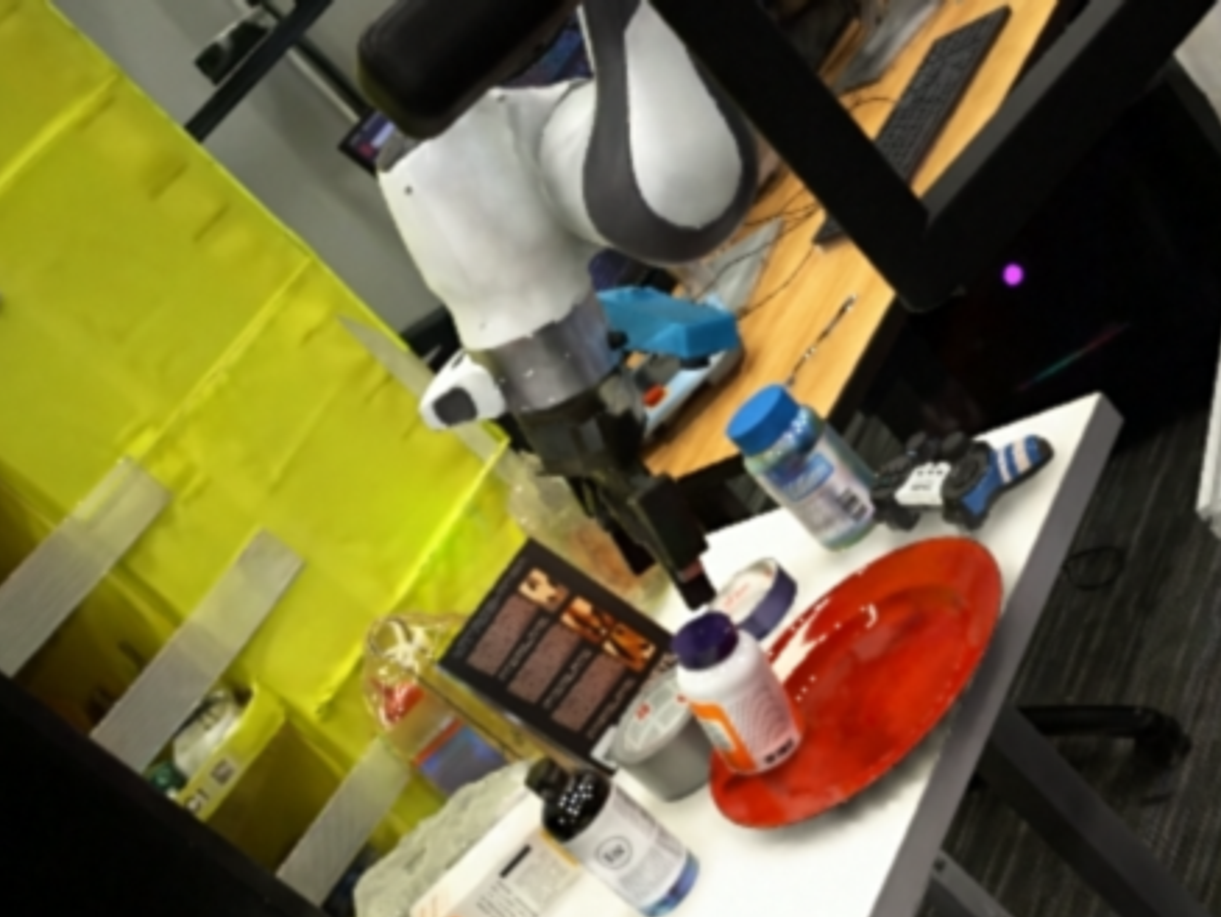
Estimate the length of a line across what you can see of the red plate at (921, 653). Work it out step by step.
Real size: about 26.0 cm
Edges: (722, 816), (989, 549)
Size in pixels = sqrt((989 - 722)^2 + (816 - 549)^2) = 378 px
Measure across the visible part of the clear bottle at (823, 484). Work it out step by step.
Real size: about 10.7 cm
Edges: (780, 439), (869, 533)
Size in pixels = sqrt((869 - 780)^2 + (533 - 439)^2) = 129 px
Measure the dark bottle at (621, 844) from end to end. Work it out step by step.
Real size: about 11.6 cm
Edges: (563, 793), (685, 900)
Size in pixels = sqrt((685 - 563)^2 + (900 - 793)^2) = 162 px
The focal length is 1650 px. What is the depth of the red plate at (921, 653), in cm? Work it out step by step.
Distance from the camera = focal length * real size / size in pixels = 1650 * 26.0 / 378 = 113.5 cm
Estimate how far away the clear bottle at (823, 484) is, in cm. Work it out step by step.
Distance from the camera = focal length * real size / size in pixels = 1650 * 10.7 / 129 = 136.9 cm
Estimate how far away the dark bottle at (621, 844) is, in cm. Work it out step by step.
Distance from the camera = focal length * real size / size in pixels = 1650 * 11.6 / 162 = 118.1 cm
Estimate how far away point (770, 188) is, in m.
2.40
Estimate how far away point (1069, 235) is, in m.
2.46
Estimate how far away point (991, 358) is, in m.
2.62
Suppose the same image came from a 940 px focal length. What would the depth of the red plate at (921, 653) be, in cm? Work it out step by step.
Distance from the camera = focal length * real size / size in pixels = 940 * 26.0 / 378 = 64.7 cm
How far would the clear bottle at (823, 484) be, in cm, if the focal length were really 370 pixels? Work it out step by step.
Distance from the camera = focal length * real size / size in pixels = 370 * 10.7 / 129 = 30.7 cm
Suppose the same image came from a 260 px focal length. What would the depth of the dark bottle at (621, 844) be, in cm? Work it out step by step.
Distance from the camera = focal length * real size / size in pixels = 260 * 11.6 / 162 = 18.6 cm
